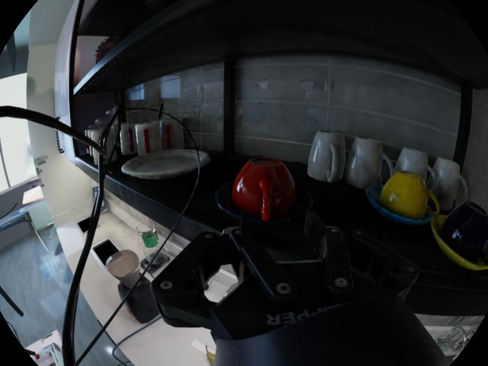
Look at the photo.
jaw tip to the red cup at (257, 182) distance (cm) = 6.9
Up/down (gripper camera) from the gripper's centerline to the yellow cup at (408, 191) = up
the white cup at (362, 167) alignment move from the gripper axis (cm) = right 20.6, then up 2.2
forward distance from the jaw tips along the approach axis to the white plate at (181, 162) (cm) = 30.7
the yellow cup at (408, 191) left/right from fingers (cm) = right 21.2
